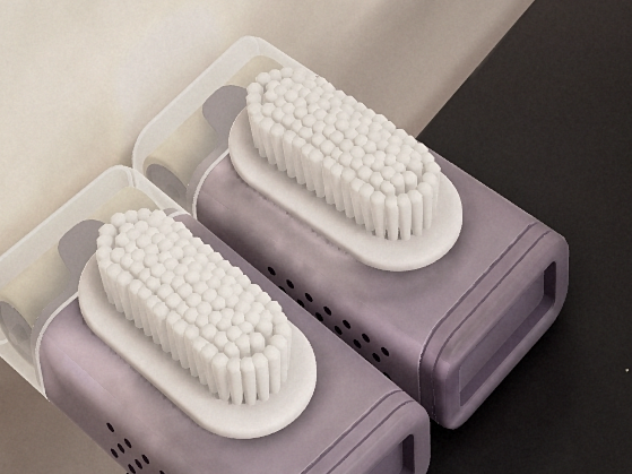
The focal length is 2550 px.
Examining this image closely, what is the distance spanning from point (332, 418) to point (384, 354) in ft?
0.14

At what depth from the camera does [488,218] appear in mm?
862

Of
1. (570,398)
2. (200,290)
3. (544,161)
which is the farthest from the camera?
(544,161)

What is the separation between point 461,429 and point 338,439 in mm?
68

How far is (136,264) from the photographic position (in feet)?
2.69

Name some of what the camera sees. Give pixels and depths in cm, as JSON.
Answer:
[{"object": "brush", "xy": [406, 223], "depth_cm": 84.3}, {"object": "purple box", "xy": [117, 421], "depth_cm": 82.4}]

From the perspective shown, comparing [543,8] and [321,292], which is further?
[543,8]

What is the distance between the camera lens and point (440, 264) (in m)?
0.85

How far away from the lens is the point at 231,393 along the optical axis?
0.81 meters

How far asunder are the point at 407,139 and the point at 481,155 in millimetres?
89

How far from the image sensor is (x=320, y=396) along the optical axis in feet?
2.68

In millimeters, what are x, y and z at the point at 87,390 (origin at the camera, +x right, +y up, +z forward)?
(-74, -50, 831)

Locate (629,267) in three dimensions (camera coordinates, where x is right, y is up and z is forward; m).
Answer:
(0.111, -0.011, 0.904)

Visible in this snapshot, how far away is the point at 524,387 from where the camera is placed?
0.87m

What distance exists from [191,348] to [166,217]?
0.167 feet

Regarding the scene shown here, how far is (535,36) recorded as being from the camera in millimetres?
972

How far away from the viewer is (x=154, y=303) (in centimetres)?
81.2

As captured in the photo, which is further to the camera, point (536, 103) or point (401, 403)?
point (536, 103)
